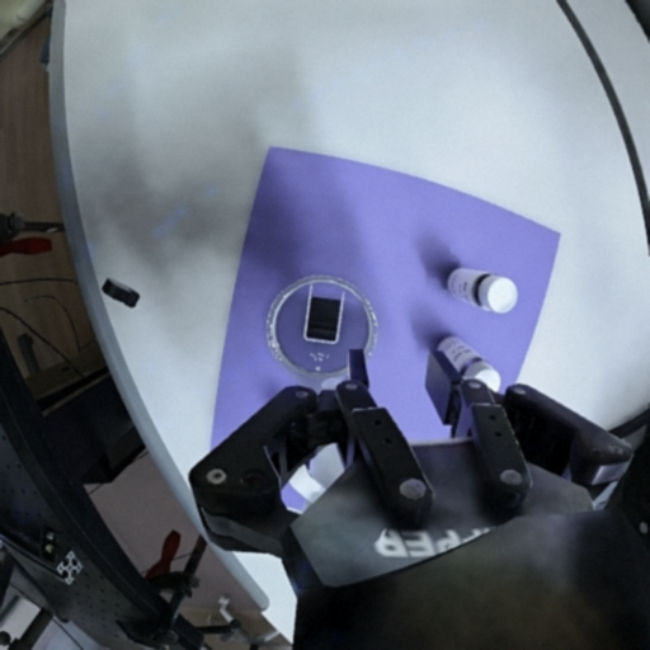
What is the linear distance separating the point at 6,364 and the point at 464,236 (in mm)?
430

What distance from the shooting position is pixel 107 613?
252mm

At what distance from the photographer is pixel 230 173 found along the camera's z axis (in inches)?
9.56

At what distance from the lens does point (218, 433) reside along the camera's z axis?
0.29m

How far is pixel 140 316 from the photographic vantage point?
273 mm

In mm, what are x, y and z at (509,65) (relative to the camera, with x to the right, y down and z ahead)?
(170, -239, 205)

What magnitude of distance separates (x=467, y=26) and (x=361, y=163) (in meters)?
0.19

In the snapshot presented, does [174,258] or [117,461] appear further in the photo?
[117,461]

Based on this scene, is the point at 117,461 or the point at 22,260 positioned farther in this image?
the point at 22,260

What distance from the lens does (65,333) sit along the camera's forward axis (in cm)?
106.5

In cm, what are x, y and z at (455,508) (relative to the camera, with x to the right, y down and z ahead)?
(3.1, 4.3, 6.6)

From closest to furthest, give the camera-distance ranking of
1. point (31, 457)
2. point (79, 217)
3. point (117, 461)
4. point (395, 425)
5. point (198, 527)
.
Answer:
point (395, 425), point (31, 457), point (79, 217), point (198, 527), point (117, 461)

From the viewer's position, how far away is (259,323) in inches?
10.47

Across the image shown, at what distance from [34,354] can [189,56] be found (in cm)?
149.0

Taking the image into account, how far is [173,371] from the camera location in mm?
283

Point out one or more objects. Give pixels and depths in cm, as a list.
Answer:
- bottle [462, 288]: 21.2 cm

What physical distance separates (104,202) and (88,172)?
4.4 cm

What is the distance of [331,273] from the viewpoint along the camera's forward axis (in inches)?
10.03
